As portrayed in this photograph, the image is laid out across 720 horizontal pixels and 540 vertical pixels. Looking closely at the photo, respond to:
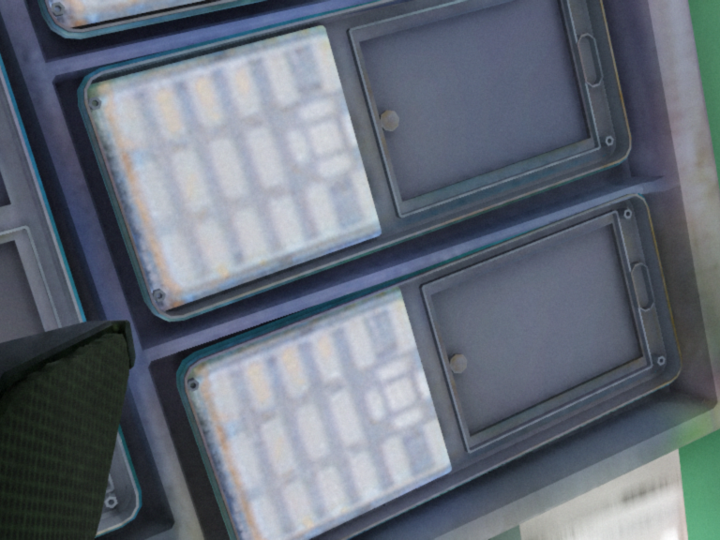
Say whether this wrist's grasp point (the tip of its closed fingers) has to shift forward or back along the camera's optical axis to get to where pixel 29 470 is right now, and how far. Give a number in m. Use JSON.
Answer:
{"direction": "back", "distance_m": 0.029}

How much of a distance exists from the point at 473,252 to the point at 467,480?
57mm

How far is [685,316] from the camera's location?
0.259 meters

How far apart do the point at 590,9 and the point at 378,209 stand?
77 millimetres

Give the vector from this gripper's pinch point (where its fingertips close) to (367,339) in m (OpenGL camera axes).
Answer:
(-0.012, -0.008, -0.125)

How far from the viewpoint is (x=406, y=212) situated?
237 mm

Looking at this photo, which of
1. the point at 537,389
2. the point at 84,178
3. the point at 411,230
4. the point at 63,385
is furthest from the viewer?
the point at 537,389

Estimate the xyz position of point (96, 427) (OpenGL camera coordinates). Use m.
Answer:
(-0.026, -0.016, -0.098)

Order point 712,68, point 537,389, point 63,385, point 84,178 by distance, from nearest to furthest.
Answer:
point 63,385
point 84,178
point 537,389
point 712,68

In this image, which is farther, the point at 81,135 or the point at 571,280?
the point at 571,280

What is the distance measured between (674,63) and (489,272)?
0.071m

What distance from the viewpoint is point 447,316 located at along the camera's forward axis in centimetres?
24.6

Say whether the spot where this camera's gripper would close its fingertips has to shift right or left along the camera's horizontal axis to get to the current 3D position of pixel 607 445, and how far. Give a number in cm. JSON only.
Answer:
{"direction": "right", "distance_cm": 5.1}

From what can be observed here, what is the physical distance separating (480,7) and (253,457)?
12.1 centimetres

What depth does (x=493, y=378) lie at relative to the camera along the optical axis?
9.97 inches

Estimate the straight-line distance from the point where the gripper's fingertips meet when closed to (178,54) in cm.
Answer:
12.2

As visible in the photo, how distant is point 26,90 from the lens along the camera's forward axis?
0.654ft

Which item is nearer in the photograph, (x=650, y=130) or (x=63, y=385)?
(x=63, y=385)

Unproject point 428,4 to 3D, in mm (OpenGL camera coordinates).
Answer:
(17, 64, -234)

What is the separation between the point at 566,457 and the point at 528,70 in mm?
100

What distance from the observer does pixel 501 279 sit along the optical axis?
25.1 centimetres

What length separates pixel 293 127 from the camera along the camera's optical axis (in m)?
0.223

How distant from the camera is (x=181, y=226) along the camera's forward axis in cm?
21.6

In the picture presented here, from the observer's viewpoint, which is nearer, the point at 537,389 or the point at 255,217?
the point at 255,217

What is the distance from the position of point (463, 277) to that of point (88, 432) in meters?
0.158

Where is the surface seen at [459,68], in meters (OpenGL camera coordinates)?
(0.025, 0.050, -0.241)

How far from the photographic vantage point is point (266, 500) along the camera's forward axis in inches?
9.03
